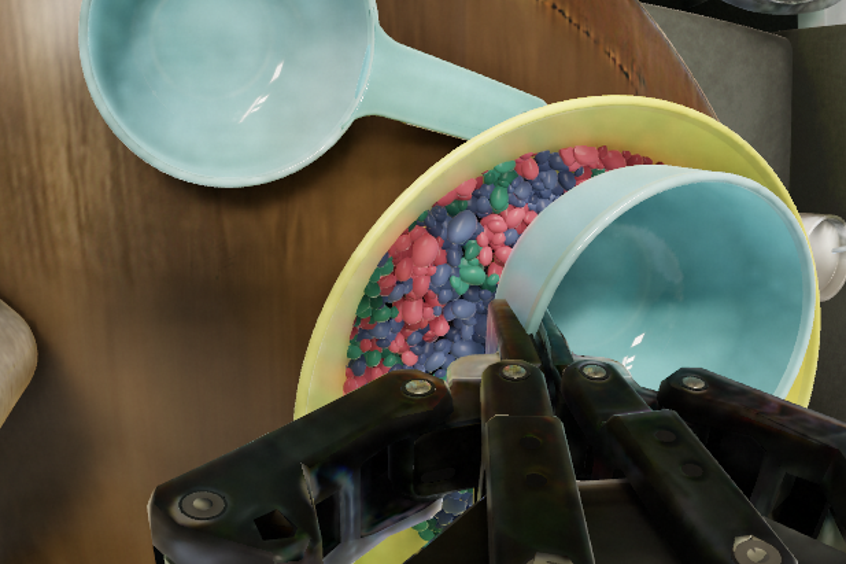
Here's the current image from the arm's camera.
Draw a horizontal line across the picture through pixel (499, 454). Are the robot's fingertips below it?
No.
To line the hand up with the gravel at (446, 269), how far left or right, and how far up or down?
Left by 15 millimetres / up by 7 millimetres.
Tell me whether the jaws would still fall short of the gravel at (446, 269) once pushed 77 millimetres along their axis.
No.
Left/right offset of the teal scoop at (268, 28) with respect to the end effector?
Left by 69 millimetres.
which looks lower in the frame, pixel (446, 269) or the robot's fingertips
The robot's fingertips.
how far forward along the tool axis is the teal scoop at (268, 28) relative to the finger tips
57 millimetres.
